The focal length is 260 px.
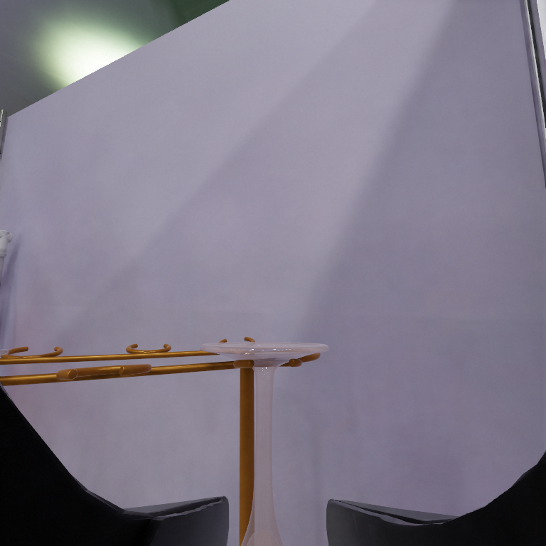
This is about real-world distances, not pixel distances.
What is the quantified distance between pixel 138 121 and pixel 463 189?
603 mm

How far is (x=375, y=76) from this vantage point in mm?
361

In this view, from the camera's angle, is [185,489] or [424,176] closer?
[424,176]

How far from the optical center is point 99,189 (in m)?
0.566

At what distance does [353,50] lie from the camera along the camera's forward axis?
0.379 metres

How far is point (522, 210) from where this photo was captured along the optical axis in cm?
27.9

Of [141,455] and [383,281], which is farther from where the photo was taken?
[141,455]

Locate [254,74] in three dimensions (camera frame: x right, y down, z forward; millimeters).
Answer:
(-32, -340, 444)

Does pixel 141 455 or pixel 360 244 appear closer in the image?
pixel 360 244

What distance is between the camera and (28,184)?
2.249 feet

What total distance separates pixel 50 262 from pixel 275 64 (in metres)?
0.633

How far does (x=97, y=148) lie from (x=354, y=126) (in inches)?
22.19

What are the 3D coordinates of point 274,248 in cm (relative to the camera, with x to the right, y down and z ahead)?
(0.2, -3.7, 38.6)

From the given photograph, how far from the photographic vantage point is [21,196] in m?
0.690

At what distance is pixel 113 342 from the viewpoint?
1.604ft

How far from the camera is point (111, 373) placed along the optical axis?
0.127 m

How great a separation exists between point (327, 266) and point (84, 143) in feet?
2.126

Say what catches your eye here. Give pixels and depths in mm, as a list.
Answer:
- translucent pink wine glass (259,533): 119 mm
- gold metal rack (244,458): 172 mm
